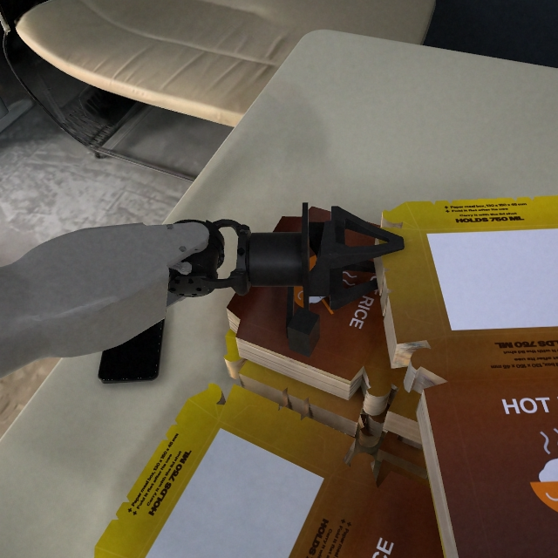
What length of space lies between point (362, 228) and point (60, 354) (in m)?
0.32

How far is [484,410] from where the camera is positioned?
44.2 cm

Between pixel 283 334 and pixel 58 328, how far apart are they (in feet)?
0.75

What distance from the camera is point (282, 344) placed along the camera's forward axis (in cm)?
59.2

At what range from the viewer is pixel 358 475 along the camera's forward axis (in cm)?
54.2

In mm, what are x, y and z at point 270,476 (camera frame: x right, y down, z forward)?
(-8, 194, 549)

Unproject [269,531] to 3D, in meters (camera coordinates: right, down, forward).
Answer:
(-0.009, 0.235, 0.519)

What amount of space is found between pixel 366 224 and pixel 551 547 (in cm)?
31.6

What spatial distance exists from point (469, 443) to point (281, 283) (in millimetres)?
239

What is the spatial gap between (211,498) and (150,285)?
0.705 feet

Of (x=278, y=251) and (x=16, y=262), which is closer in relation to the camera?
(x=16, y=262)

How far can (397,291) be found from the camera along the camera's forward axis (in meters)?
0.52

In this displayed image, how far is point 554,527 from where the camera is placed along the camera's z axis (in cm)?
38.5

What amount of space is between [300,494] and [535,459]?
222mm

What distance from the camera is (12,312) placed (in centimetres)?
47.2

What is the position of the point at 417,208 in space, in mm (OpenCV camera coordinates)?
(147, -75, 592)

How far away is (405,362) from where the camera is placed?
0.51 metres

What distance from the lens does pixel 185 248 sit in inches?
21.48

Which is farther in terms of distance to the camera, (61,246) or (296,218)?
(296,218)

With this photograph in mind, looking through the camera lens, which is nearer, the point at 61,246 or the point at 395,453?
the point at 61,246

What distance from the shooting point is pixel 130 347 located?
2.423 feet

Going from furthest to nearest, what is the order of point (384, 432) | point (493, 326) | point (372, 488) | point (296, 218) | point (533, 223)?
1. point (296, 218)
2. point (384, 432)
3. point (533, 223)
4. point (372, 488)
5. point (493, 326)

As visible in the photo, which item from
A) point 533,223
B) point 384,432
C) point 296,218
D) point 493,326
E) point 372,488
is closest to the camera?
point 493,326
